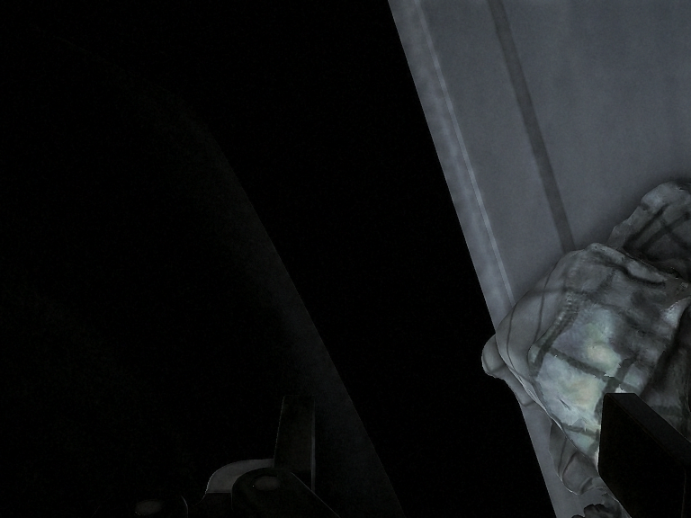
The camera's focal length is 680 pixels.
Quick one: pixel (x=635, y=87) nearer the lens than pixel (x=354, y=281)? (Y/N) Y
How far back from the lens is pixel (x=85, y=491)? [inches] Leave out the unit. 11.9
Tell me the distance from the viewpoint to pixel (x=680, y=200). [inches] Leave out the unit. 16.2
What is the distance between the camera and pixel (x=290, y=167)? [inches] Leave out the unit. 22.8
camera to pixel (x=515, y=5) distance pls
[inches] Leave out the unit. 16.2
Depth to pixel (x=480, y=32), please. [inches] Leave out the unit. 16.2
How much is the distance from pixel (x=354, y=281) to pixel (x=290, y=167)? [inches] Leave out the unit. 4.4
